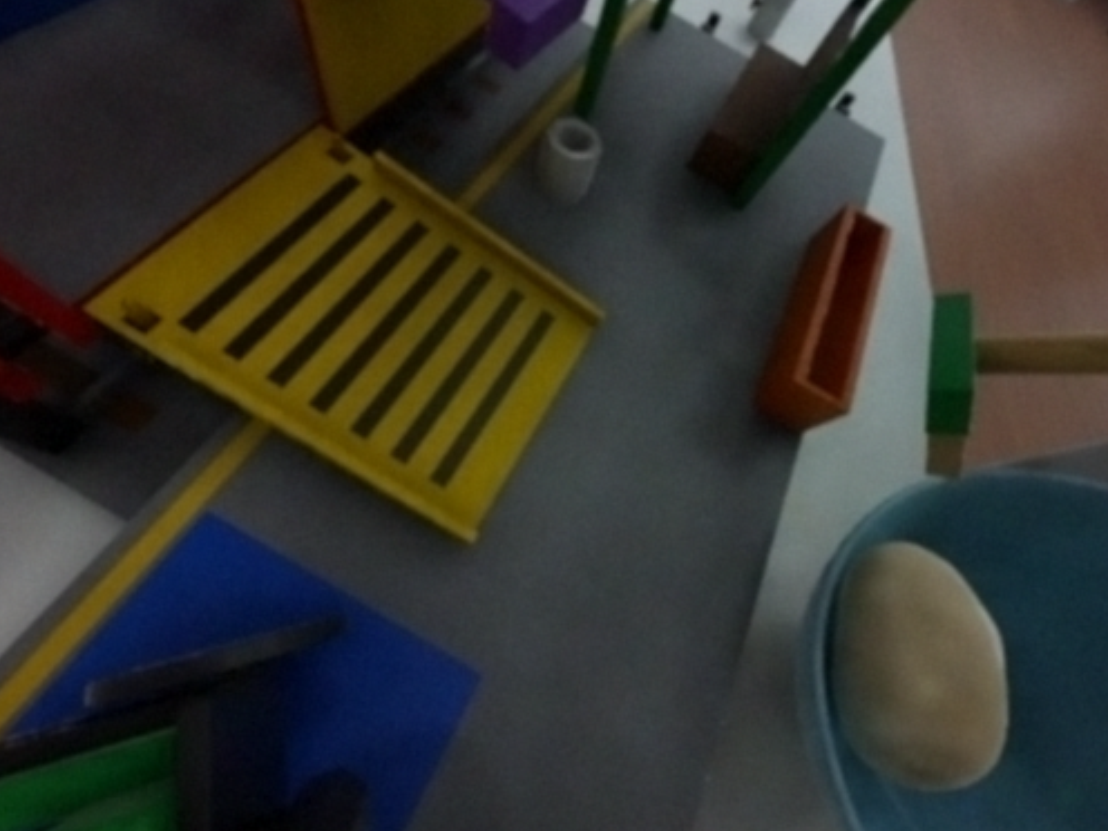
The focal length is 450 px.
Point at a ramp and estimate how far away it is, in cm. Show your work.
Location: (459, 371)
Edges: (203, 214), (540, 419)
Size in pixels = √((540 − 203)² + (419 − 214)²) = 394 px
Actual size ≈ 12.4 cm
Depth = focal length × actual size ÷ size in pixels = 450 × 12.4 ÷ 394 = 14.2 cm
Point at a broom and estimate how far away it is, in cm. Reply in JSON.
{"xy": [946, 445], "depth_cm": 10.8}
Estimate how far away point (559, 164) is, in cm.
18.1
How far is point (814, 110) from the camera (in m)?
0.175
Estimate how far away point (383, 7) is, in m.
0.150
